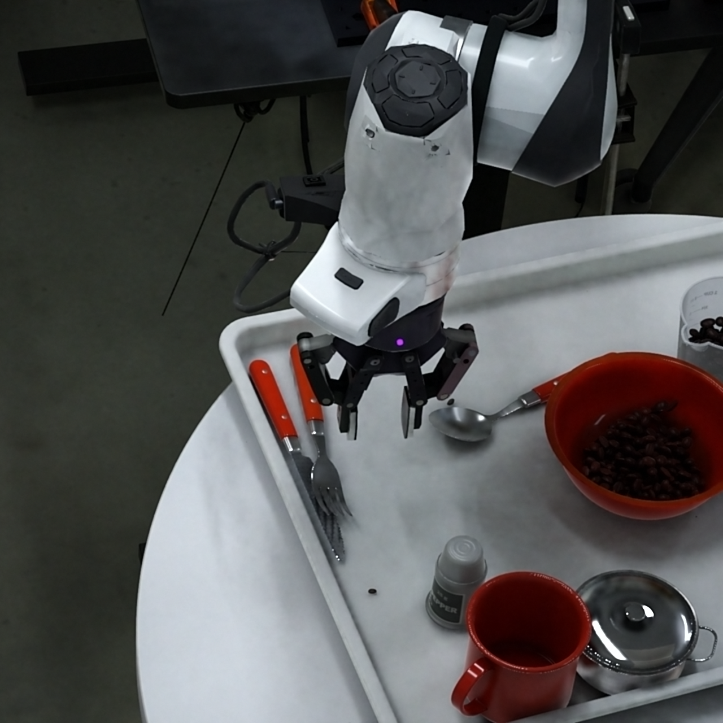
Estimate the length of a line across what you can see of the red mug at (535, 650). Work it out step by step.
True span ≈ 7.9 cm
Edge pixels: (468, 639), (578, 658)
Span in pixels = √((578 - 468)² + (658 - 639)²) = 112 px
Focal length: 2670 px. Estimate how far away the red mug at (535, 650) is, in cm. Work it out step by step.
Depth = focal length · true span / span in pixels = 2670 · 7.9 / 112 = 188.3 cm
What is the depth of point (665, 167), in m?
3.328
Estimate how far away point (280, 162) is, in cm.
340.9
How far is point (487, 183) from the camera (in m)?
2.547
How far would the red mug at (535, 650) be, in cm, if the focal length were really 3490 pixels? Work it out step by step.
Depth = focal length · true span / span in pixels = 3490 · 7.9 / 112 = 246.2 cm
